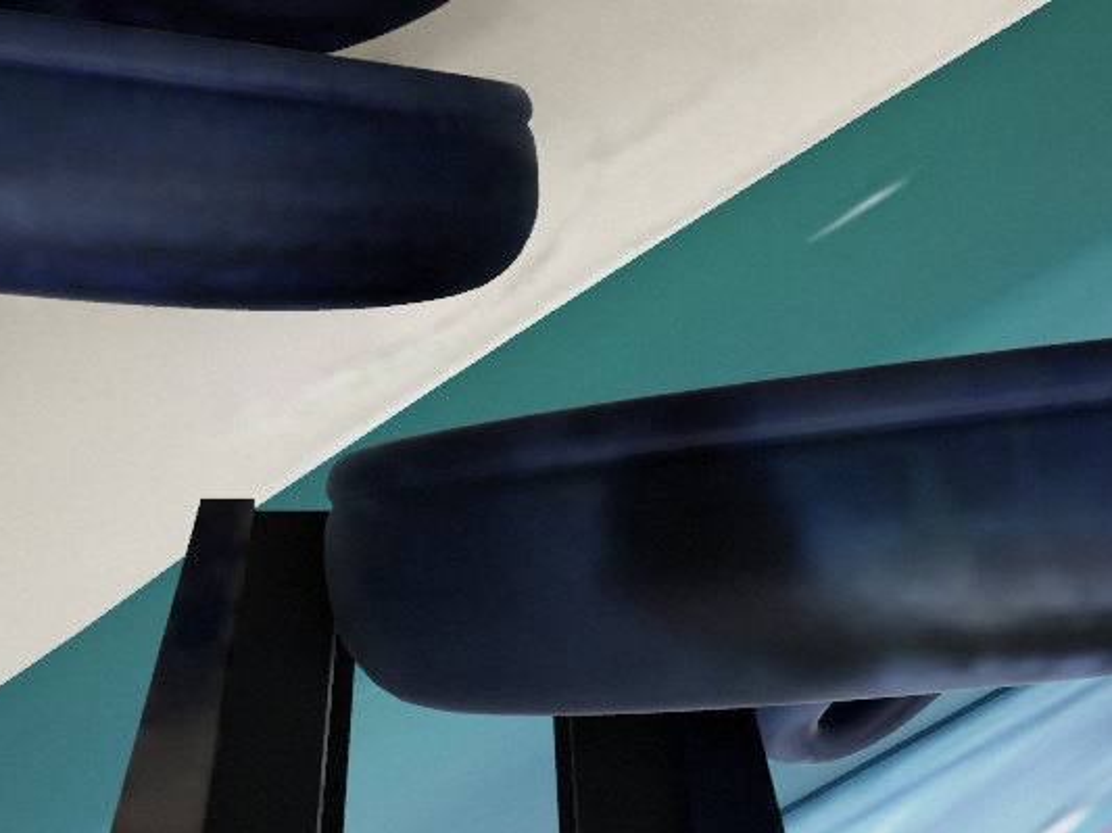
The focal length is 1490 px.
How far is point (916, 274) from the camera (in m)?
0.317
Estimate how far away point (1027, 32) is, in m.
0.270
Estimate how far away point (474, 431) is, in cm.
9.7
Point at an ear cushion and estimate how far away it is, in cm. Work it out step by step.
Position in the image: (303, 216)
Edge pixels: (149, 306), (176, 33)
Size in pixels = √((176 − 149)² + (306 − 33)²) = 274 px
Real size ≈ 2.2 cm
Distance from the camera = focal length × real size ÷ size in pixels = 1490 × 2.2 ÷ 274 = 12.0 cm
